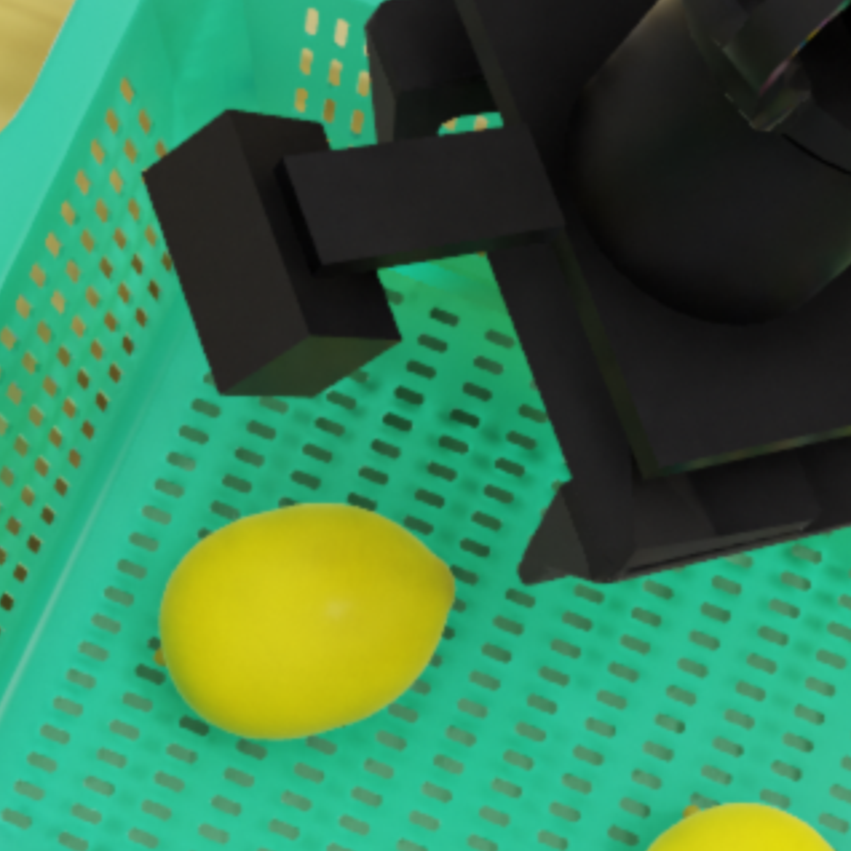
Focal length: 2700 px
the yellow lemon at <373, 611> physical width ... 7.1 cm.
